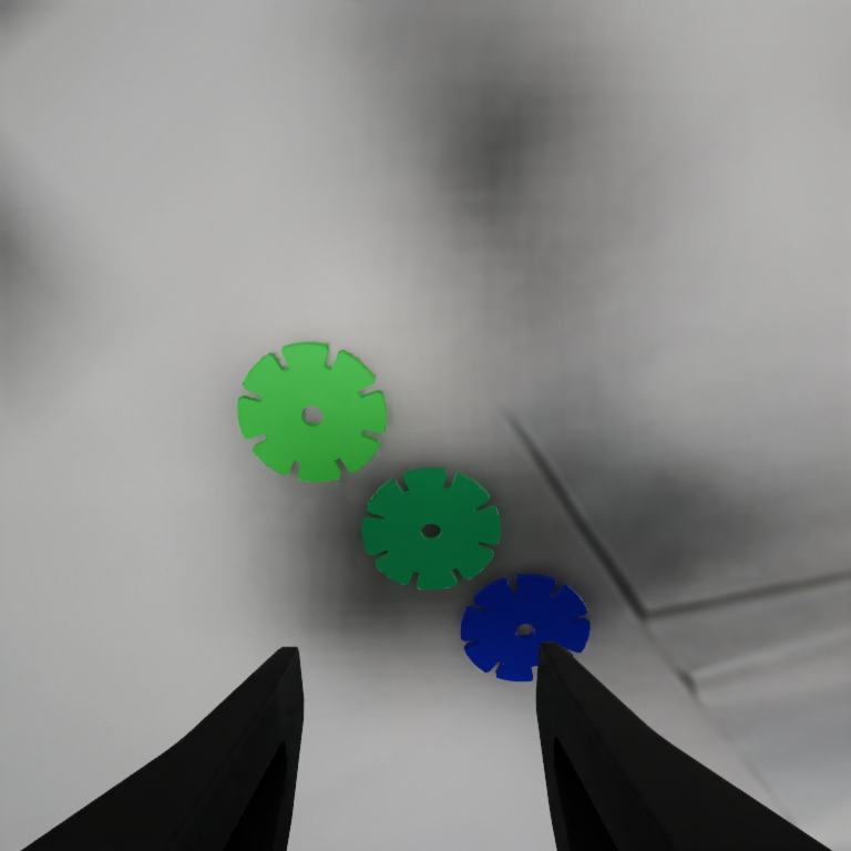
* **end effector approach distance the spot at pixel <351, 421>:** 0.047 m.
* **L/R offset from the jaws to the green snowflake block seen at <429, 509>:** Right by 0.002 m.
* **the green snowflake block seen at <429, 509> forward offset from the fingertips along the gripper's pointing direction:** 0.047 m.
* **the lime snowflake block seen at <280, 390> z distance from camera:** 0.144 m.
* **lateral gap from the jaws to the lime snowflake block seen at <280, 390>:** Left by 0.030 m.
* **the blue snowflake block seen at <490, 635> side relative to gripper (left/right):** Right.
